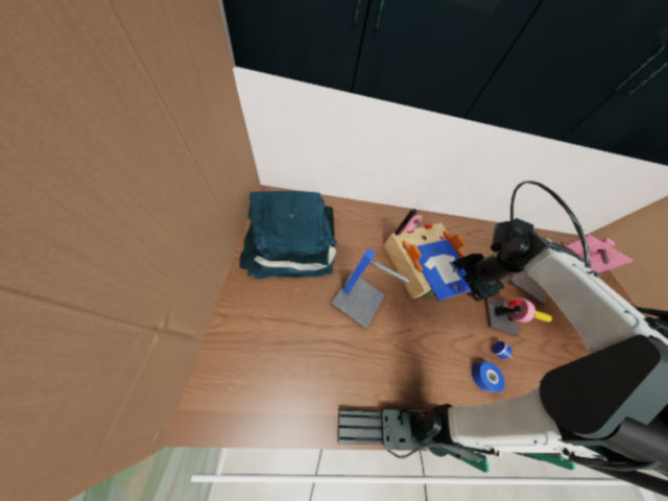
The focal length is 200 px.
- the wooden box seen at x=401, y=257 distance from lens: 68.7 cm
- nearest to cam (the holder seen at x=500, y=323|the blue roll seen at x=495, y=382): the blue roll
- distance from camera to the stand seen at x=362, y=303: 63.0 cm
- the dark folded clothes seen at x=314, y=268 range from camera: 62.4 cm
